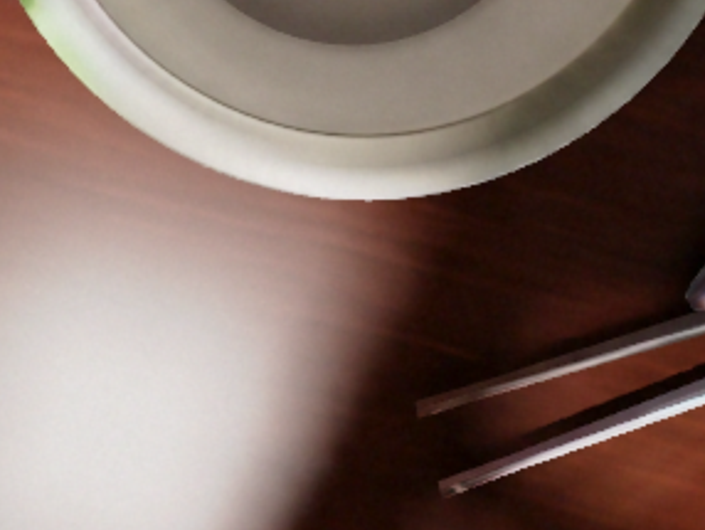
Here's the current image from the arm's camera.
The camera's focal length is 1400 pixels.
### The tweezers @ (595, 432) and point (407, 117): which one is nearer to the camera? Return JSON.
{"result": "point (407, 117)"}

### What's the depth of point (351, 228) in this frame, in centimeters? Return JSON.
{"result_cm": 24.5}

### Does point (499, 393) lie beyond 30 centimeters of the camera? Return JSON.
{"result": false}

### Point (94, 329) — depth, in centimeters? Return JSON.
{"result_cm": 24.9}

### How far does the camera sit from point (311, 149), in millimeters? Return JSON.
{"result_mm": 146}

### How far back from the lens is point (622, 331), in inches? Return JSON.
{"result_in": 9.9}

